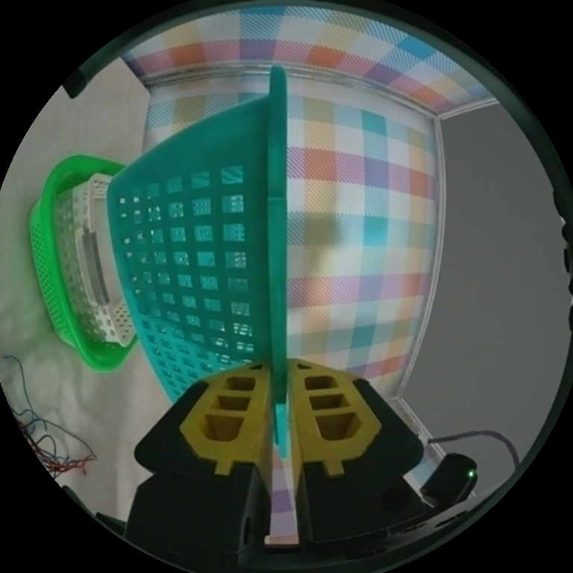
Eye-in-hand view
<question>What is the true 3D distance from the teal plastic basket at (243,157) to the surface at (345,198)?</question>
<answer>Approximately 52 cm.</answer>
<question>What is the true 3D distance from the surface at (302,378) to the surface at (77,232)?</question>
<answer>Approximately 26 cm.</answer>
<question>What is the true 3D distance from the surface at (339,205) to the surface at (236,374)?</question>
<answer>Approximately 54 cm.</answer>
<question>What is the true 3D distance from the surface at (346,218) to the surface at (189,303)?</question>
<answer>Approximately 46 cm.</answer>
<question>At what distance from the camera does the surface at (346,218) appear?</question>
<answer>It's 53 cm away.</answer>
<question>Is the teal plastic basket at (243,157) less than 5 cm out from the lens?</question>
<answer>no</answer>
